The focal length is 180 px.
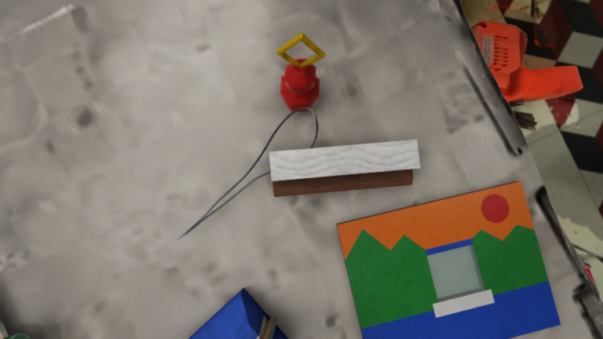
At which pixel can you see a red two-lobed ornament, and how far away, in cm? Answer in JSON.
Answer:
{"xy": [299, 82], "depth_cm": 11.5}

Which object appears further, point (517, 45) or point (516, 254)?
point (517, 45)

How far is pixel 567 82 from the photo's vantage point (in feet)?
0.78

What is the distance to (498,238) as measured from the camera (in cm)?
15.0

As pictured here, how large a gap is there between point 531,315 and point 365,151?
0.19 m

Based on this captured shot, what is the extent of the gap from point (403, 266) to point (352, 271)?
0.04m

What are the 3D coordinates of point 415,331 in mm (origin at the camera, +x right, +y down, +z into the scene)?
(91, 130, 145)

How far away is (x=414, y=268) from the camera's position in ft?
0.48

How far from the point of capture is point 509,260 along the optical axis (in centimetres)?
14.9

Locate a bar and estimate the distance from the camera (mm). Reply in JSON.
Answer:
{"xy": [392, 155], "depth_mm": 130}

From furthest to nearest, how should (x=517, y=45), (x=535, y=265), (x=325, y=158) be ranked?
(x=517, y=45), (x=535, y=265), (x=325, y=158)

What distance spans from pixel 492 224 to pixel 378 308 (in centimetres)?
11.7

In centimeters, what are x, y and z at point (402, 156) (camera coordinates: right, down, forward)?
(7.2, -0.9, 13.0)

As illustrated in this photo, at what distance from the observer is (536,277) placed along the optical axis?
0.490 feet

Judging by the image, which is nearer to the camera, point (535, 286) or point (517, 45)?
point (535, 286)

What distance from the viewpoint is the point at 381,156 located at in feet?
0.43

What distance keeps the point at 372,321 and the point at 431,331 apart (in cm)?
4.8

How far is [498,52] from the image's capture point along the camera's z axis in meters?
0.22

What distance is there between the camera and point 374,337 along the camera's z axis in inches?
5.69
